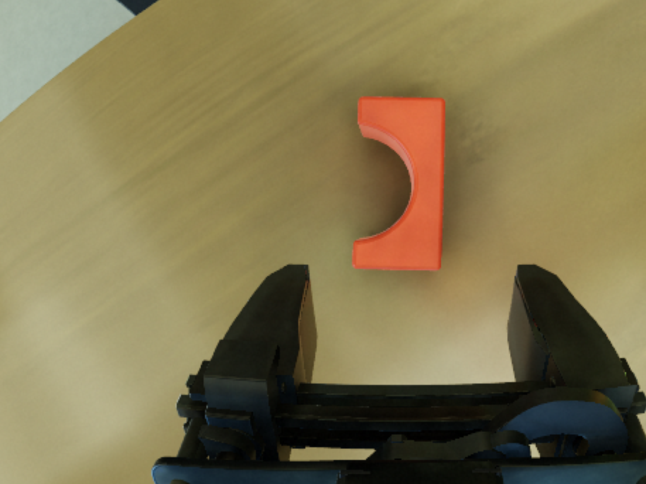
<question>How far is the red arch block displaced sideways from the gripper fingers?</question>
<answer>For the red arch block: 0.5cm to the right.</answer>
<question>Hand frame: the red arch block's up/down offset from the tool axis?</question>
<answer>Around 3.5cm up, I think.</answer>
<question>How far past the fingertips, in the pointing direction, is the red arch block?</question>
<answer>Looks like 5.2cm.</answer>
<question>What's the approach-axis offset to the spot at x=385, y=265 from the fingertips?</question>
<answer>About 3.1cm.</answer>
